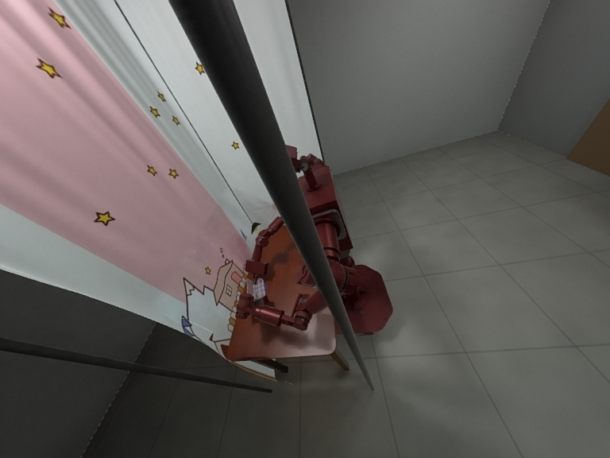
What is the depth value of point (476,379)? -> about 44.2 inches
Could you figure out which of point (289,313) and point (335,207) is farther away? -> point (289,313)
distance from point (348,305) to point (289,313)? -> about 24.3 inches
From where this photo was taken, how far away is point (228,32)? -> about 2.6 inches
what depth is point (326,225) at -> about 25.6 inches
